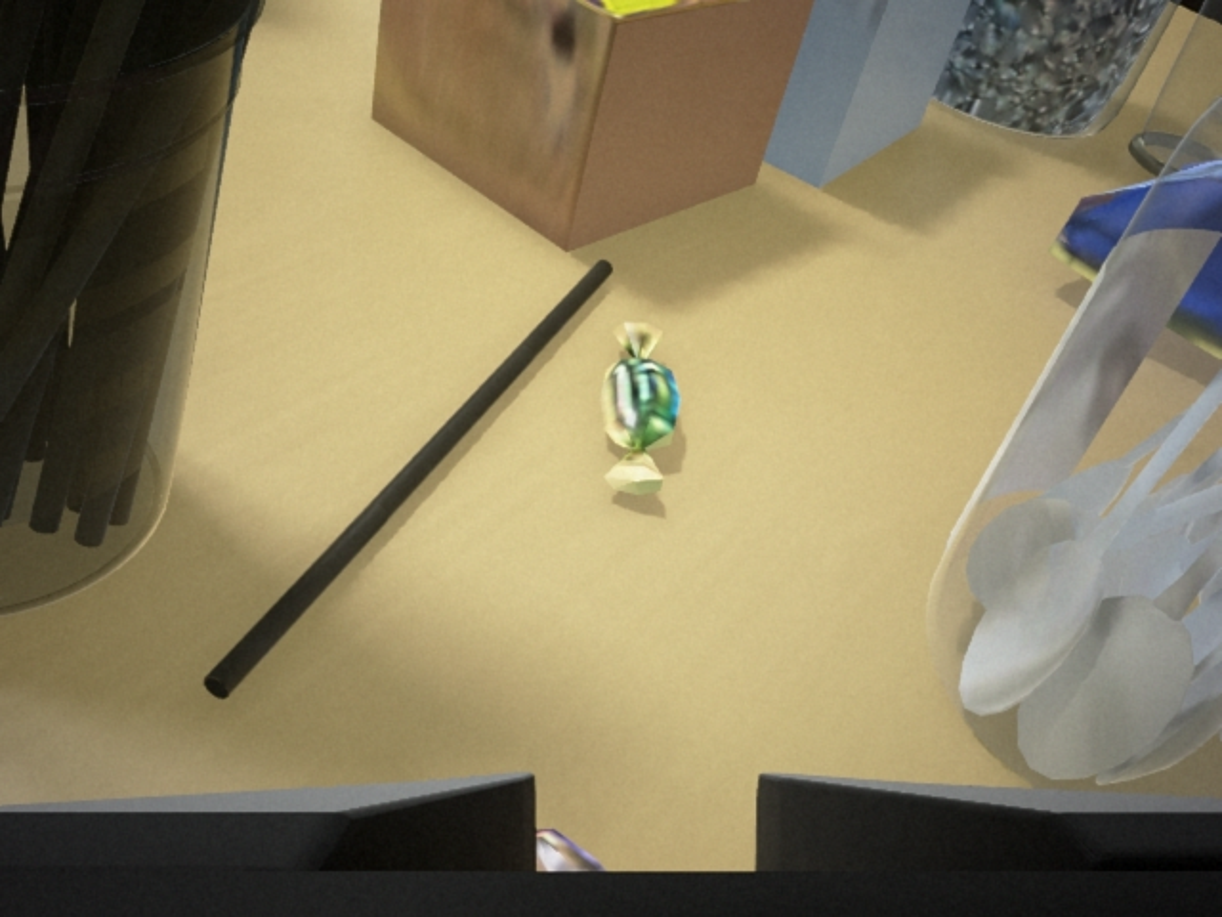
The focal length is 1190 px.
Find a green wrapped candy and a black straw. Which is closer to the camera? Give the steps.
Green wrapped candy: pixel (638, 425), depth ≈ 31.1 cm
Black straw: pixel (335, 560), depth ≈ 25.8 cm
Compare the depths: 25.8 < 31.1
Closer: black straw
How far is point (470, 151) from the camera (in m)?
0.401
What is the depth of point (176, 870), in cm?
4.4
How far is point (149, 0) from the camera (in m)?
0.196
